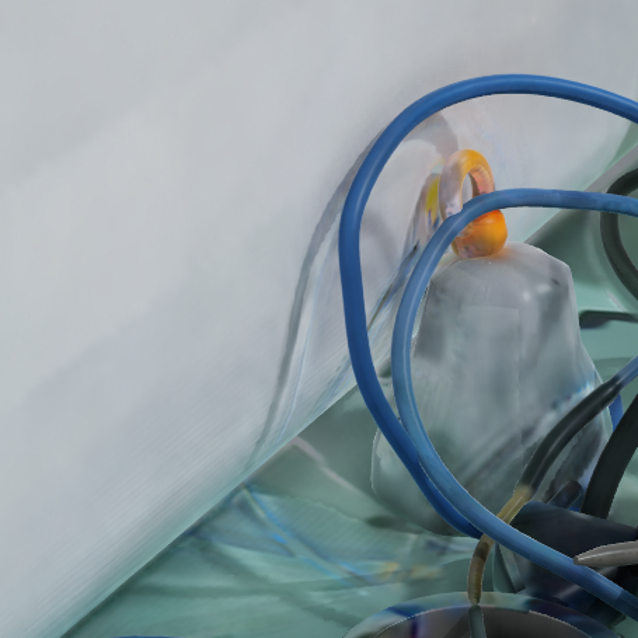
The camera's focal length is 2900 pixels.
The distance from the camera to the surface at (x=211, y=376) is 0.54 m.
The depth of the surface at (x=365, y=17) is 0.56 m.
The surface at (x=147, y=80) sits 0.49 m from the camera.
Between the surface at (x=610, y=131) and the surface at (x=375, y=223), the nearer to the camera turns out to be the surface at (x=375, y=223).
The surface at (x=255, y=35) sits 0.52 m from the camera.
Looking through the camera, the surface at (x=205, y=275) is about 0.53 m away.
